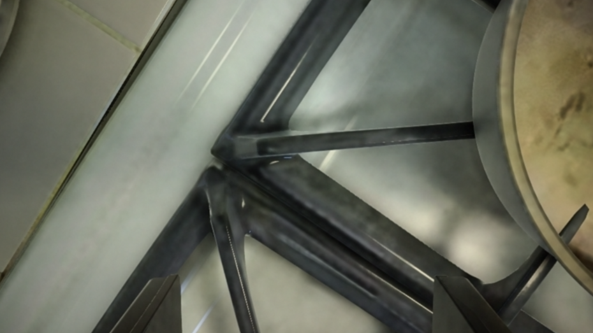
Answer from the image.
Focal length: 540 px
Need the closer of point [136, 310] and the burner grate near [293, 237] to the camera.
=> Point [136, 310].
Say how far the burner grate near [293, 237] is from point [142, 228].
=> 6.6 centimeters.
Depth check: which is nearer the camera, point [204, 179] or point [486, 31]?
=> Point [486, 31].
is point [514, 49] behind point [0, 65] depth-wise
True or false?
=> False.
Depth reading at point [142, 228]?
=> 23.2 centimeters.
Please tell me the depth of point [151, 51] as seen from the camera.
=> 23.1 centimeters.
